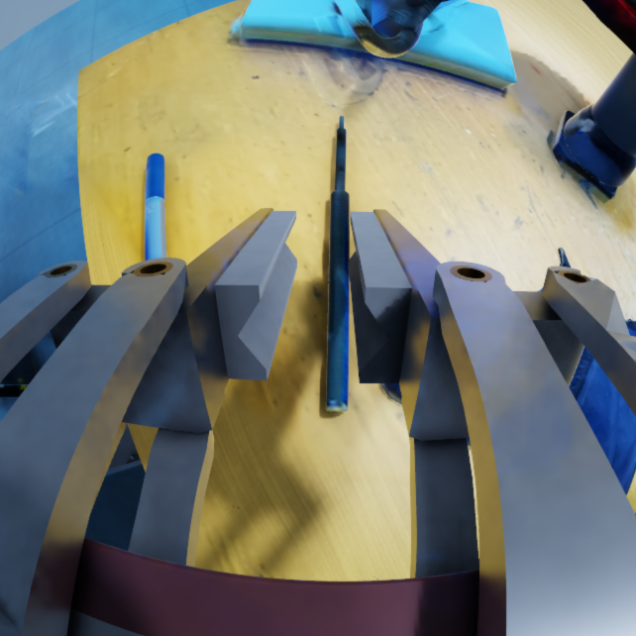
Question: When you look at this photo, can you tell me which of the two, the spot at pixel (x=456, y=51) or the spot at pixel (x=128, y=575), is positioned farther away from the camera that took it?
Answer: The spot at pixel (x=456, y=51).

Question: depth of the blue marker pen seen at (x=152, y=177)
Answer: 15.0 centimeters.

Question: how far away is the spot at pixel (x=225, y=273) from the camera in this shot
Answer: 6.2 centimeters.

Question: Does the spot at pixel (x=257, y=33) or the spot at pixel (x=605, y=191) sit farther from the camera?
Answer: The spot at pixel (x=257, y=33).

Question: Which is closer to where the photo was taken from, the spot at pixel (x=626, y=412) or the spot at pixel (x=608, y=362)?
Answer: The spot at pixel (x=608, y=362).

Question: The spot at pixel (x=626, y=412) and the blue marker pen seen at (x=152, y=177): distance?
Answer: 25.1 centimeters.

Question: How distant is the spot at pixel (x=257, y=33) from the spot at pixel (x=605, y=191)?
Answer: 22.2 centimeters.

